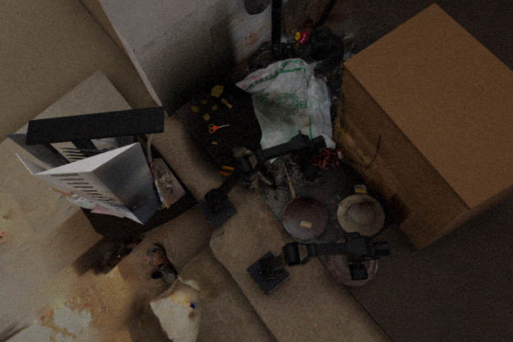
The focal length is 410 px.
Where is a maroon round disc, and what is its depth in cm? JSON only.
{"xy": [291, 214], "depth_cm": 192.8}
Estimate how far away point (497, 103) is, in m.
1.348
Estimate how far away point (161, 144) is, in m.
2.299
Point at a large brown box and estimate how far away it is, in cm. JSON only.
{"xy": [459, 88], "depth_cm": 139.1}
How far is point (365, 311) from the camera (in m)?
1.753
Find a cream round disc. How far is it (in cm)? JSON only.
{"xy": [361, 208], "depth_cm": 183.7}
